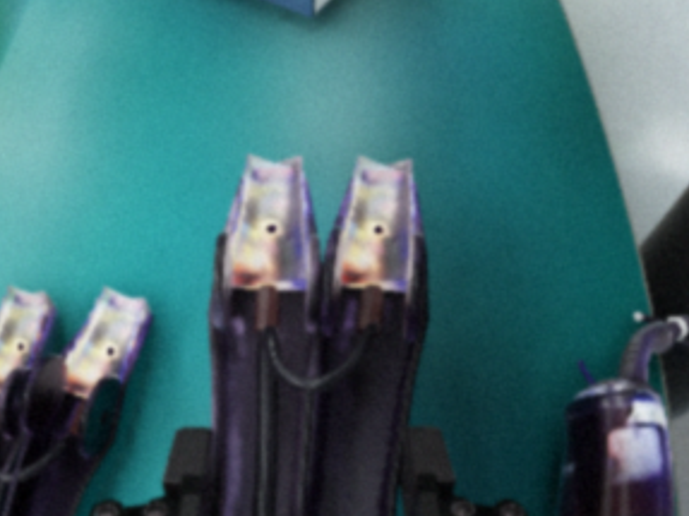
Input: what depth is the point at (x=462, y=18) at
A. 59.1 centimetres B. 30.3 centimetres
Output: B
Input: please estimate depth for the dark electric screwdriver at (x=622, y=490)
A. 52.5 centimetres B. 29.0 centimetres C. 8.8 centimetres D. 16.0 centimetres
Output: D
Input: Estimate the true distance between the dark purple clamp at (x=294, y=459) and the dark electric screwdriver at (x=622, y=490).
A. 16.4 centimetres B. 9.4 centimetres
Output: B
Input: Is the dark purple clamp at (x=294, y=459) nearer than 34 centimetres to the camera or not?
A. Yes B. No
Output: A
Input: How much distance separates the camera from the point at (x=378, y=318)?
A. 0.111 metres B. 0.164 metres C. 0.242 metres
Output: B
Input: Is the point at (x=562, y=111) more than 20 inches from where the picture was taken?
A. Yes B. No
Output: B
